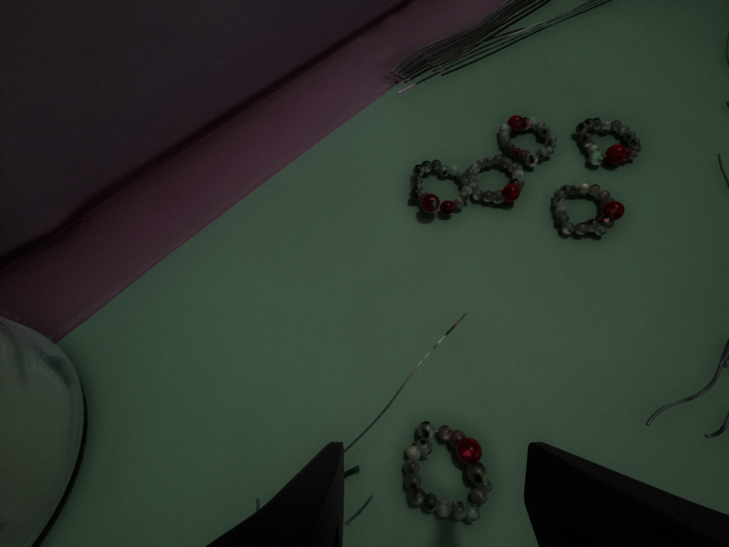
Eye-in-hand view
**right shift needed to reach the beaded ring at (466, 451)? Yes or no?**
Yes

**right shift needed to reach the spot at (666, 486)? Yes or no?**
Yes

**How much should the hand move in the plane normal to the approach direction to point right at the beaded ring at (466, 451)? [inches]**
Right by 0.6 in, then down by 0.8 in

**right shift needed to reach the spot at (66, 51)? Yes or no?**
No

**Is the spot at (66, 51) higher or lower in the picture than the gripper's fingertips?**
Higher

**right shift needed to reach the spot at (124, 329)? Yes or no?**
No

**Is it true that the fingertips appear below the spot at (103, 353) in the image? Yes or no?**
Yes

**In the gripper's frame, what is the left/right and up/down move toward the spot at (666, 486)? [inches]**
Right by 3.0 in, then down by 1.2 in

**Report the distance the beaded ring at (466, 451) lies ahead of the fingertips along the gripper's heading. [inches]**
Approx. 1.3 in

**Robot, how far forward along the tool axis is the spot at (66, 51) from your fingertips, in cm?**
Approx. 7.2 cm

